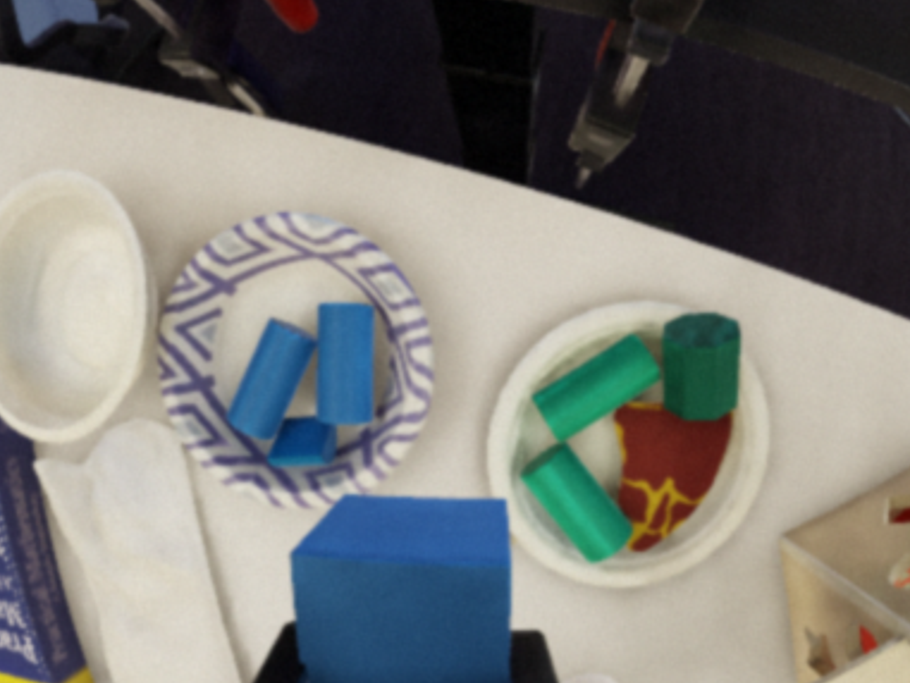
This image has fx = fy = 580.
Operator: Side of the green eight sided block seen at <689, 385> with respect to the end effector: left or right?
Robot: right
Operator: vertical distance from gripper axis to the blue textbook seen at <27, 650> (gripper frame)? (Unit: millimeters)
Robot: down: 175
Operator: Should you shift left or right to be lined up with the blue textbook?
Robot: left
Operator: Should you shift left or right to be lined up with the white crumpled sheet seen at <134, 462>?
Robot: left
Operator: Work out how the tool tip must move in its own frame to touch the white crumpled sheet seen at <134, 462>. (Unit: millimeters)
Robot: left: 188 / down: 29 / forward: 233
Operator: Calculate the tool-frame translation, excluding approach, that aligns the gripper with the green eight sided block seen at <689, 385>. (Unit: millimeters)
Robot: right: 117 / up: 30
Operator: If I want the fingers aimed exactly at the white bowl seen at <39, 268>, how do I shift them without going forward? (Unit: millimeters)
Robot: left: 265 / up: 90
